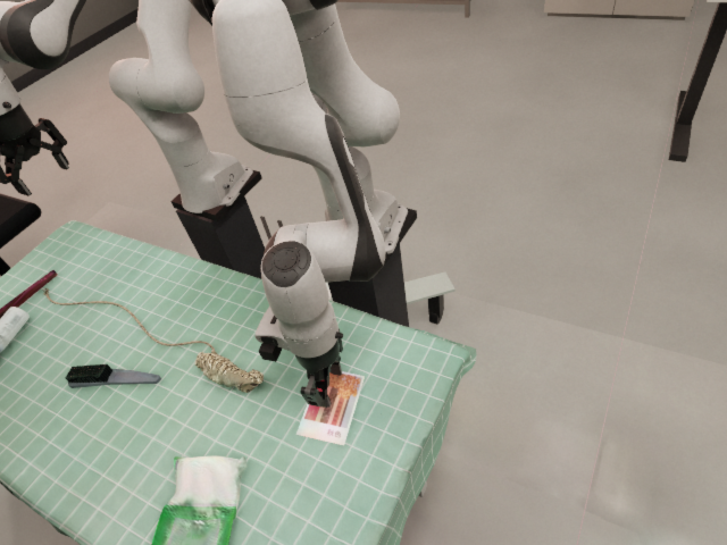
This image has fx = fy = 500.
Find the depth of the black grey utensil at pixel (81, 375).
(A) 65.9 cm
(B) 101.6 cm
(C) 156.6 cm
B
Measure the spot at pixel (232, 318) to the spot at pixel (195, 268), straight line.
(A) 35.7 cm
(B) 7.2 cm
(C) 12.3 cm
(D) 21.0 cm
D
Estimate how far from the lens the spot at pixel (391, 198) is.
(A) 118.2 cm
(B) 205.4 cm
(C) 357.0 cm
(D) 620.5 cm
A
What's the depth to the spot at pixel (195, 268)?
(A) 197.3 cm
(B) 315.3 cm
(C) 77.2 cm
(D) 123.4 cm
D
